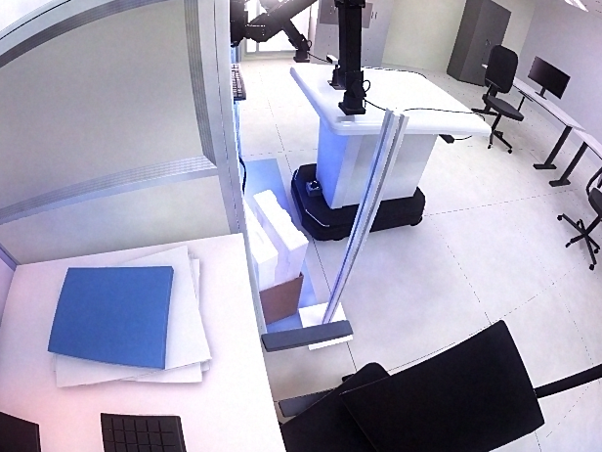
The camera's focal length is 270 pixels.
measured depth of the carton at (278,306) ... 1019 mm
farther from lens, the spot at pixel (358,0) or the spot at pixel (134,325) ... the spot at pixel (358,0)
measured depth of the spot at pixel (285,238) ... 802 mm
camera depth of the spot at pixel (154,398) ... 295 mm
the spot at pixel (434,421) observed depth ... 376 mm
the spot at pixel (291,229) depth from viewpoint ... 835 mm
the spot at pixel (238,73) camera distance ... 1071 mm
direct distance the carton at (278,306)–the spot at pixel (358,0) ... 1044 mm
